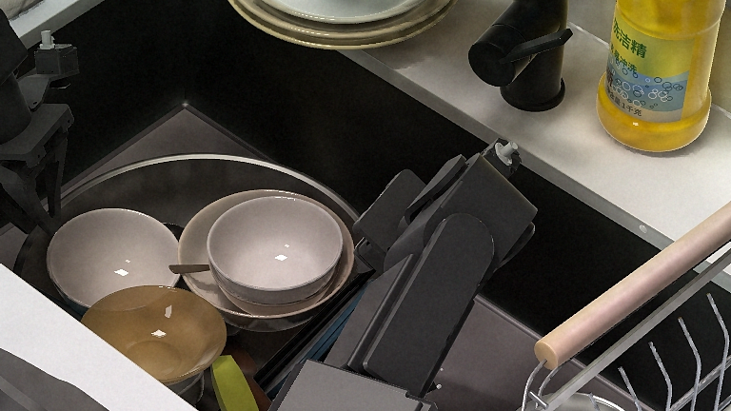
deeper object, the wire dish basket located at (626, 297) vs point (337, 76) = point (337, 76)
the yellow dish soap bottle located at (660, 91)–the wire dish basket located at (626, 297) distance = 0.36 m
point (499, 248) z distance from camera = 1.48 m
